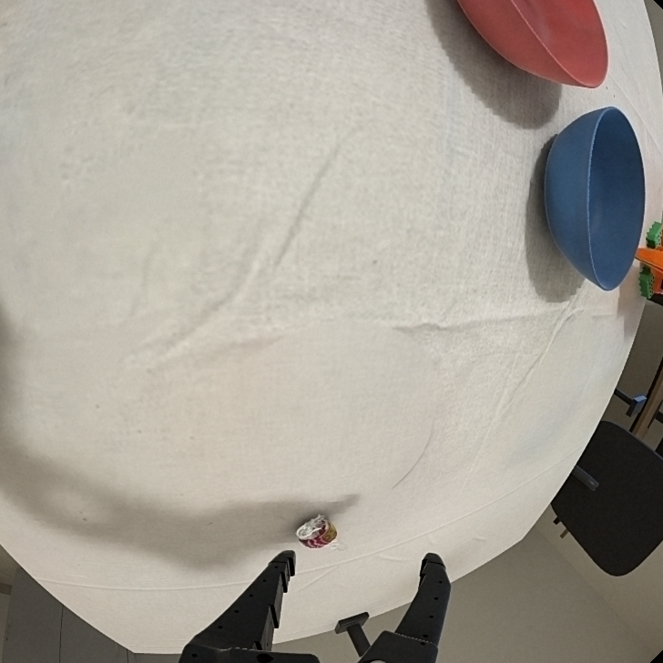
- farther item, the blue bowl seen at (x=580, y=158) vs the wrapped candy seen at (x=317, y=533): wrapped candy
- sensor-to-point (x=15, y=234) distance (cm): 8.1
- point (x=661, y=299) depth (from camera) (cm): 104.6
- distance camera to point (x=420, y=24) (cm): 10.2
